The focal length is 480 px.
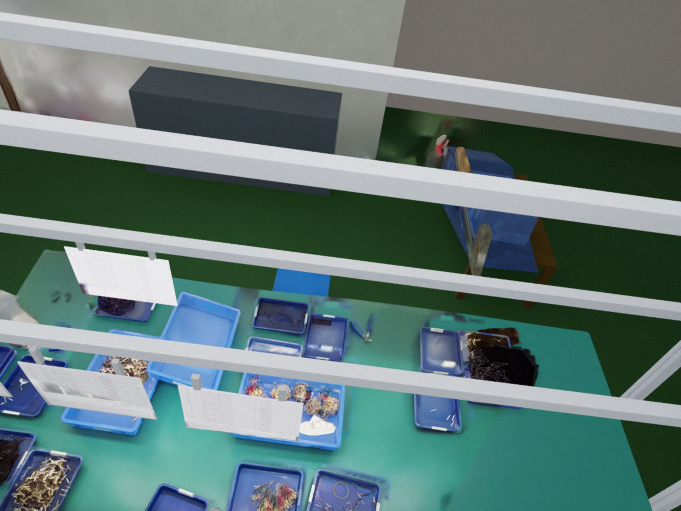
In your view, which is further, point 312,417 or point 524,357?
point 524,357

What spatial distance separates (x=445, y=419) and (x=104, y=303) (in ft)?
4.580

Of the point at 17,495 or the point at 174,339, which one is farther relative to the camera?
the point at 174,339

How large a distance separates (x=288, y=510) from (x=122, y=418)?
642mm

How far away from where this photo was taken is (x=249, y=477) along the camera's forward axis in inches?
60.18

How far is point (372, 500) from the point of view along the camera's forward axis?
1.521m

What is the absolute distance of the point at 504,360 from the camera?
6.232 ft

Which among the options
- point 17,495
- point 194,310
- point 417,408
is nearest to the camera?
point 17,495

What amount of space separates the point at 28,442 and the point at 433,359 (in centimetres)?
144.1

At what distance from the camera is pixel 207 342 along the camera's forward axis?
1842 mm

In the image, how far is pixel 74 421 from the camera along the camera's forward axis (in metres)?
1.532

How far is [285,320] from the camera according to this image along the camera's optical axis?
1.972 m

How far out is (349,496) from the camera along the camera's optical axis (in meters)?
1.520

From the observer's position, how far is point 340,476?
1.539m

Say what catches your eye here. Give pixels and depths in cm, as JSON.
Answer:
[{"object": "tray", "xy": [314, 347], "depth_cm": 189.9}]

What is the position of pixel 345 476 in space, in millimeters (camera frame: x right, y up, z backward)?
(15, -713, -1539)

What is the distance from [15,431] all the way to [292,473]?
897mm

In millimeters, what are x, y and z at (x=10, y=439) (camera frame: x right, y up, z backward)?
(-1059, -590, -1532)
